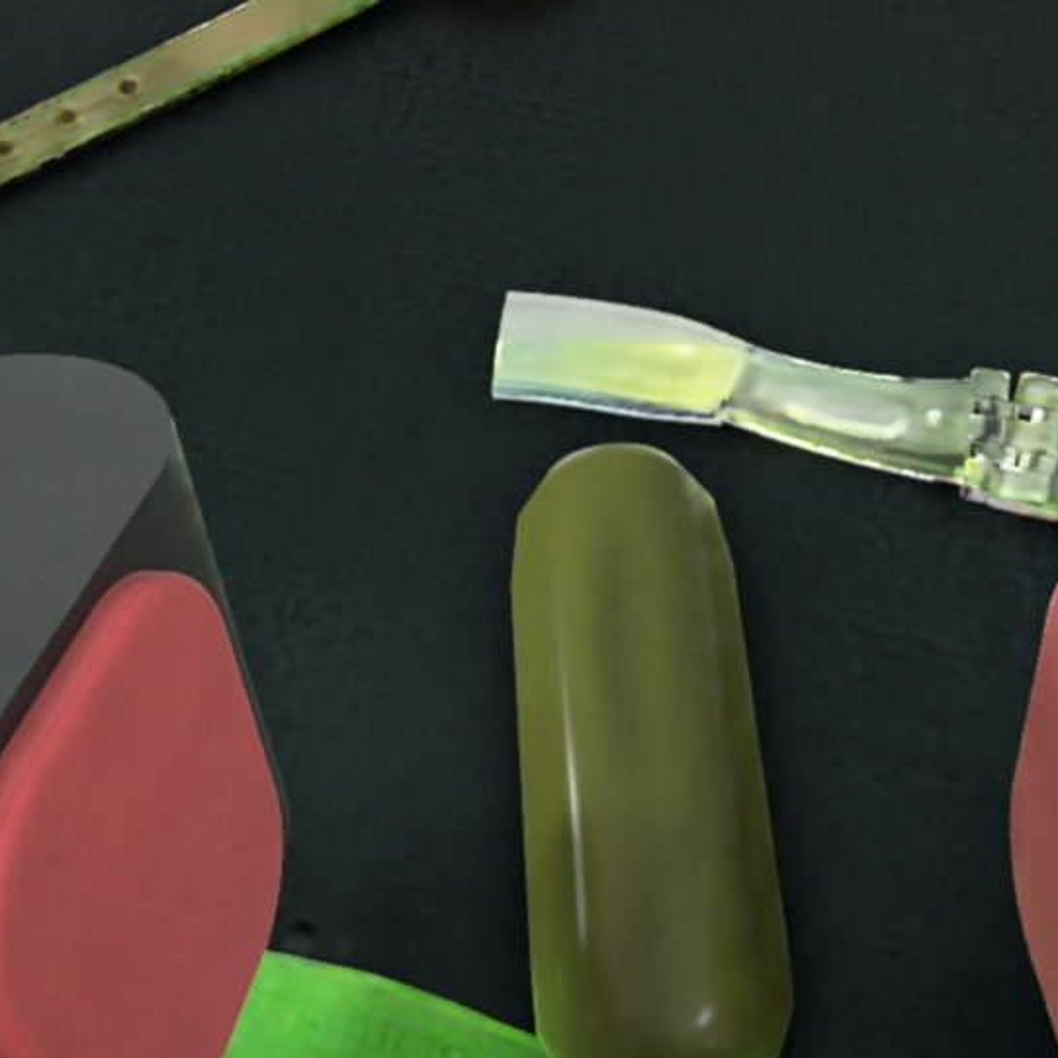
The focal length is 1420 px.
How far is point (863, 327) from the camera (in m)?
0.175
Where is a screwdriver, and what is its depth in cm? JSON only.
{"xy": [622, 632], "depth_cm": 13.1}
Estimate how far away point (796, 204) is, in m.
0.185
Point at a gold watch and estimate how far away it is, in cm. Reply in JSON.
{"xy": [106, 112], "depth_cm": 19.0}
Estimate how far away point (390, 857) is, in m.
0.144
